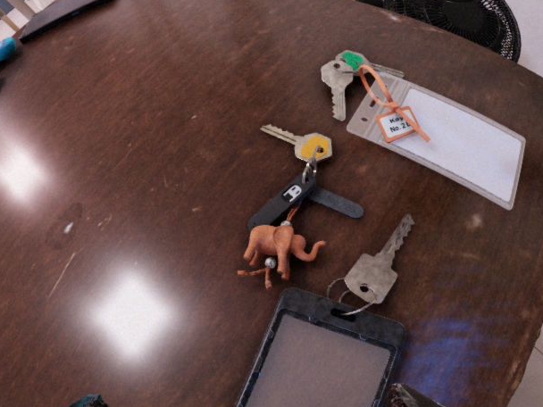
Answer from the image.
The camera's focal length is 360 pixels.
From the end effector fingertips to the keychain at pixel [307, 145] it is 0.171 meters.
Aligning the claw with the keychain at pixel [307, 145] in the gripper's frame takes 0.038 meters right and 0.034 meters up.
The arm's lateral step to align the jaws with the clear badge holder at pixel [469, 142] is 0.144 meters right.
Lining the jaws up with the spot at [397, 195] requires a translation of 0.088 meters right and 0.014 meters up.
